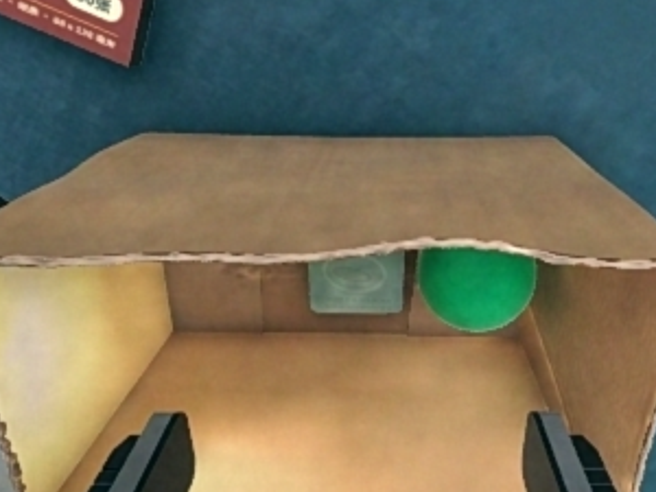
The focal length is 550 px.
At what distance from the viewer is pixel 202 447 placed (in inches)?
10.42

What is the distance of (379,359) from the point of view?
1.069ft

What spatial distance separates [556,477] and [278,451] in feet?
0.566

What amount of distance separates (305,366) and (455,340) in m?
0.095

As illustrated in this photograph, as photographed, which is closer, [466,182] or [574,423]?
[466,182]

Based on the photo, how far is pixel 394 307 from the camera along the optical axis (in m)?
0.327

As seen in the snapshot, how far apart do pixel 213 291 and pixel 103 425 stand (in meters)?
0.096

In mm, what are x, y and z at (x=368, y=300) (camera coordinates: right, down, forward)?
(26, 34, 327)

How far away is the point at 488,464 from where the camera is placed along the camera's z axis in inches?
9.70

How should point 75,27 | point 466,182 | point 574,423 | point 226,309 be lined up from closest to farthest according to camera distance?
point 466,182 < point 574,423 < point 75,27 < point 226,309

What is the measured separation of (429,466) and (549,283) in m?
0.110

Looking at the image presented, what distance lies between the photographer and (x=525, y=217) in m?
0.177

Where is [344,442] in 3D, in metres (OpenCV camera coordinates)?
(0.010, 0.096, 0.264)

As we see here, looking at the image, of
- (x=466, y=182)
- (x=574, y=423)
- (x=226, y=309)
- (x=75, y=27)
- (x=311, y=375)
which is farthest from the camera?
(x=226, y=309)

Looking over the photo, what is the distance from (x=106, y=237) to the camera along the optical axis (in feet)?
0.585

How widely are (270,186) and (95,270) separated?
0.104 m

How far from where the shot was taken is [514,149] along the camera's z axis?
0.266 meters

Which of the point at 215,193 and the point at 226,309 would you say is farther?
the point at 226,309

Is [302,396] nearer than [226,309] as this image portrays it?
Yes

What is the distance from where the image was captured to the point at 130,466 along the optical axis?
123 mm

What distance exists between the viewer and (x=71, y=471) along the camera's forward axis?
0.257 metres

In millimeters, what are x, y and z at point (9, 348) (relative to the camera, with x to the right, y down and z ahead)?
(-112, 38, 211)

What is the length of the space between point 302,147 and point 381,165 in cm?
5.4
